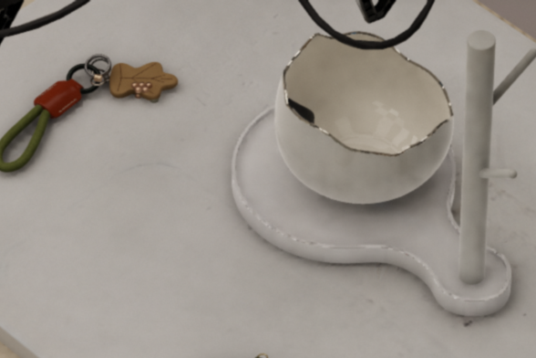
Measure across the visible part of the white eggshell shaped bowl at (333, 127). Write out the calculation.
True size ≈ 13.3 cm
Edge pixels: (275, 107), (451, 139)
Size in pixels = √((451 − 275)² + (139 − 107)²) = 179 px
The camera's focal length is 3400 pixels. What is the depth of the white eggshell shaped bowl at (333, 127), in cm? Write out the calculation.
Depth = focal length × true size ÷ size in pixels = 3400 × 13.3 ÷ 179 = 252.6 cm
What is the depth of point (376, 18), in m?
2.454
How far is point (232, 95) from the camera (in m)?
2.663
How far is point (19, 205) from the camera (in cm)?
258.3
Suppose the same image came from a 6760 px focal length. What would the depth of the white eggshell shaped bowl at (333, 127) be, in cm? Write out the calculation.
Depth = focal length × true size ÷ size in pixels = 6760 × 13.3 ÷ 179 = 502.3 cm
